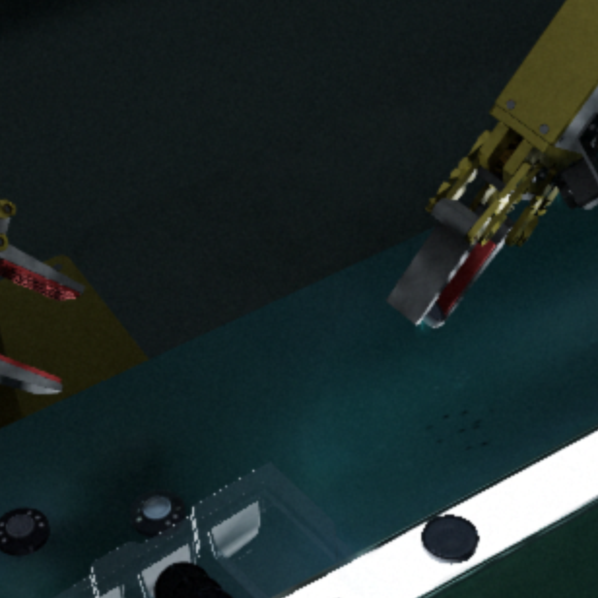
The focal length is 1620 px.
Distance of the surface at (364, 552) from the lens? No need to be exact.
~1.0 metres
Is the surface at (393, 185) less than 1 metre away from where the picture was taken?
no
depth from camera for the surface at (255, 272)
No need to be exact.
~2.3 metres
The surface at (552, 583) and the surface at (255, 272): distance? No need to be exact.
~1.4 metres
From the camera, how far is the surface at (573, 441)? No need to be exact.
~1.1 metres
